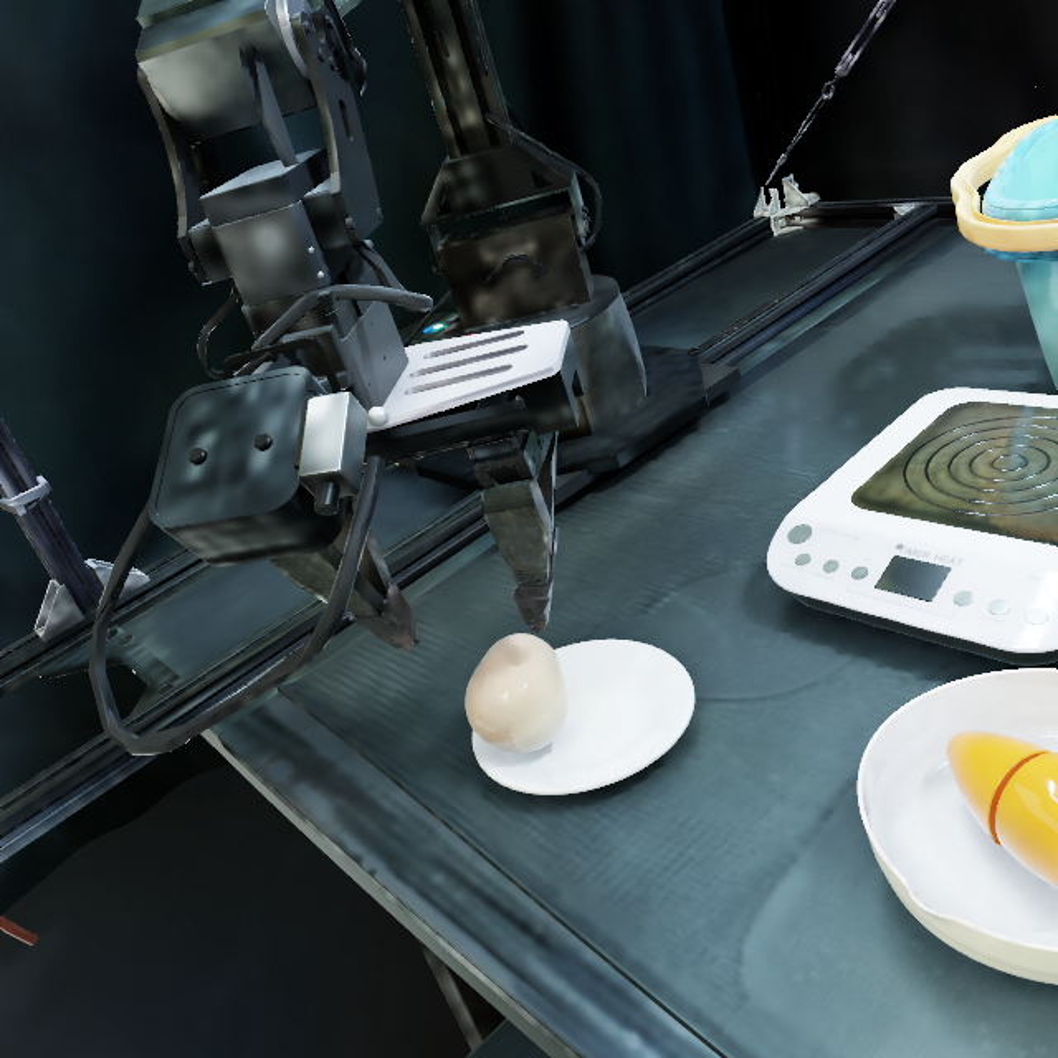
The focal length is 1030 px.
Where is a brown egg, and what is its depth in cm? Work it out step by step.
Pixel: (508, 676)
Edges: (488, 745), (551, 649)
Size in pixels = √((551 - 488)² + (745 - 649)²) = 115 px
Physical size ≈ 5.0 cm
Depth = focal length × physical size / size in pixels = 1030 × 5.0 / 115 = 44.8 cm
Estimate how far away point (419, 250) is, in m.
0.84
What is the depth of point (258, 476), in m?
0.27
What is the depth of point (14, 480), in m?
0.63
